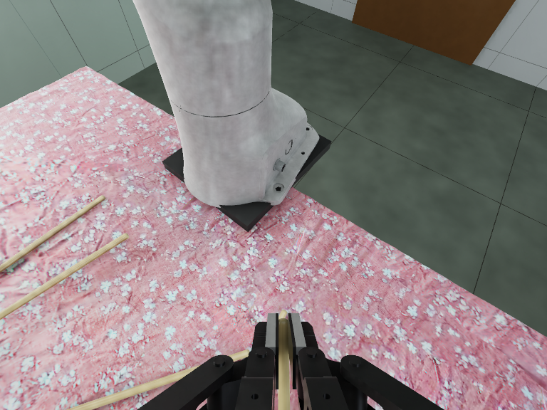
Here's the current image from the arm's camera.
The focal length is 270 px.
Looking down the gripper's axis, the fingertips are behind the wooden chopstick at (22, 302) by 124 millimeters.
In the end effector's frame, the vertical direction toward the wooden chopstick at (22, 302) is down.
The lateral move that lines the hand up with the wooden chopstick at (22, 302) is 274 millimeters left.
